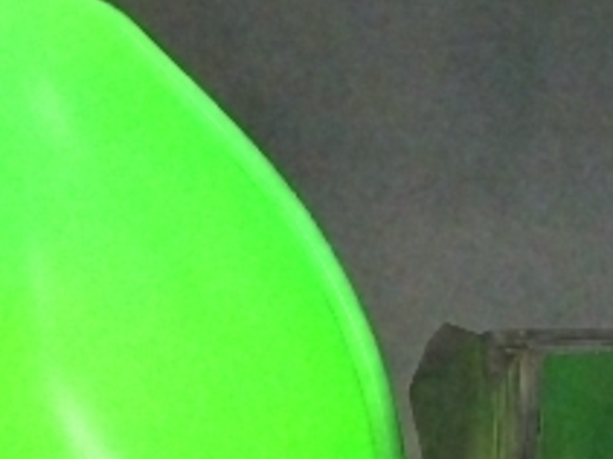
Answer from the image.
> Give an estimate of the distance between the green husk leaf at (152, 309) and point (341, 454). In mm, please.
16 mm.
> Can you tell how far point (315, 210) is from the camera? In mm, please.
257 mm.
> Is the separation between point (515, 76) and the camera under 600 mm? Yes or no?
Yes.
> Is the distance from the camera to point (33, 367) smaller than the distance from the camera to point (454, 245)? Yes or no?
Yes.
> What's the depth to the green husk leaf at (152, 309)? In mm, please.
136 mm.
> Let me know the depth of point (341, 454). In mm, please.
130 mm.
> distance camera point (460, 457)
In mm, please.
122 mm.
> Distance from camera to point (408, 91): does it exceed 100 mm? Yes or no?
Yes.
